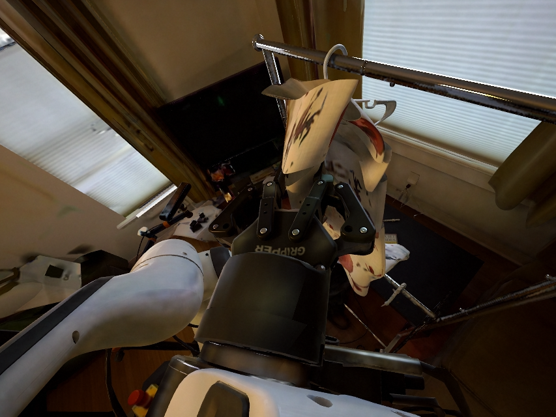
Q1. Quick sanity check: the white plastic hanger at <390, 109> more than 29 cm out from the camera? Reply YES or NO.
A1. YES.

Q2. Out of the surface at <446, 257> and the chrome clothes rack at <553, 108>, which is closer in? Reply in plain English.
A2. The chrome clothes rack at <553, 108> is nearer.

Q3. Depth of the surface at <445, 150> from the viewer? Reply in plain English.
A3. Approximately 117.6 cm.

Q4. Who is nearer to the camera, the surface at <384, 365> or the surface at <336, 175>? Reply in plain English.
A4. The surface at <384, 365>, by the look of it.

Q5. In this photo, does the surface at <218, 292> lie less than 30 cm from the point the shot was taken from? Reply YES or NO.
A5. YES.

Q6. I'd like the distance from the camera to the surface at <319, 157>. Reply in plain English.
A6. Roughly 17.8 cm.

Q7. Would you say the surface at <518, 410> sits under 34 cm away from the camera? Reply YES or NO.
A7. NO.

